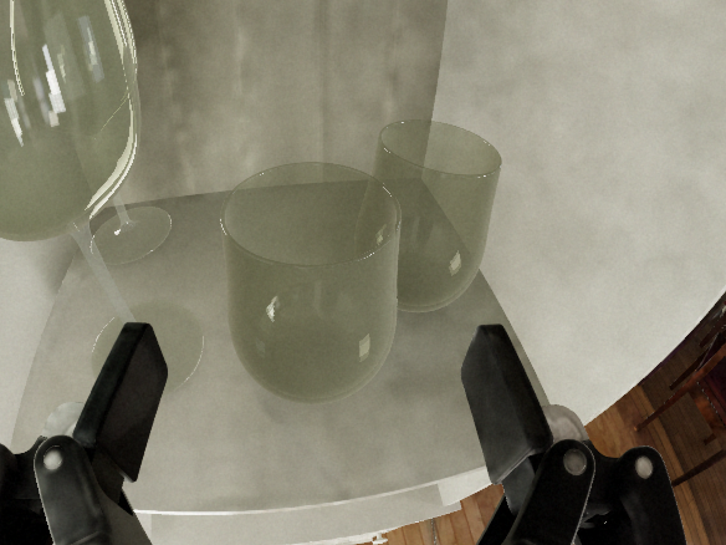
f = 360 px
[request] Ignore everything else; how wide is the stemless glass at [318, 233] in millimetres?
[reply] About 66mm.
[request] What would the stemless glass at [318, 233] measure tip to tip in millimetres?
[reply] About 110mm.
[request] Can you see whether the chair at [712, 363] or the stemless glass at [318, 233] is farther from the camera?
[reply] The chair.
